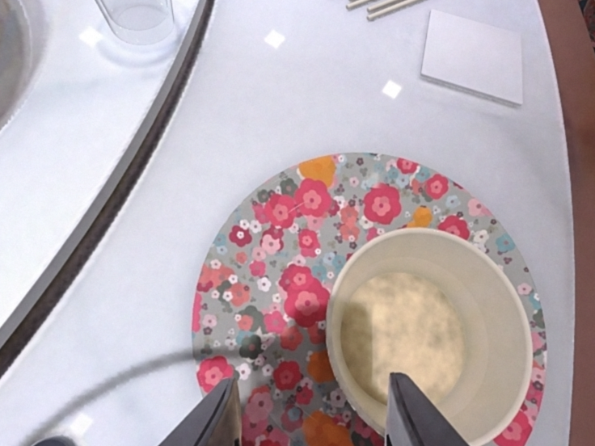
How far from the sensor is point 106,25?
283mm

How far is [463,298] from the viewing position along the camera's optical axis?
0.24 meters

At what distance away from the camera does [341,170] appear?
0.28 metres

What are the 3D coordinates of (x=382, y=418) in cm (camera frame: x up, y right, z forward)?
(-9.5, 4.2, 19.9)

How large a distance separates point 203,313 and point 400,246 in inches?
4.59

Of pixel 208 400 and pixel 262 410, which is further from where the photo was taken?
pixel 262 410

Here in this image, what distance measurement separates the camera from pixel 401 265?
24.4 cm

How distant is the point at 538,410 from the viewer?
22.7 cm

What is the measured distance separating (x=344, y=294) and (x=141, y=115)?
16.9cm

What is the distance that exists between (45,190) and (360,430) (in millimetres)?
223

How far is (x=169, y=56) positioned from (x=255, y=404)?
22.9cm

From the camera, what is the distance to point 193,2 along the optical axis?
298 mm

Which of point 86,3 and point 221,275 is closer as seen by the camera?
point 221,275

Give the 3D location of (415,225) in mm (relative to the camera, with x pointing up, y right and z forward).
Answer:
(-1, 84, 277)

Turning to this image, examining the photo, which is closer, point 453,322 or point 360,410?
point 360,410

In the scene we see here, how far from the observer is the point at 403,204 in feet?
0.92

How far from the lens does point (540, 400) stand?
22.9cm
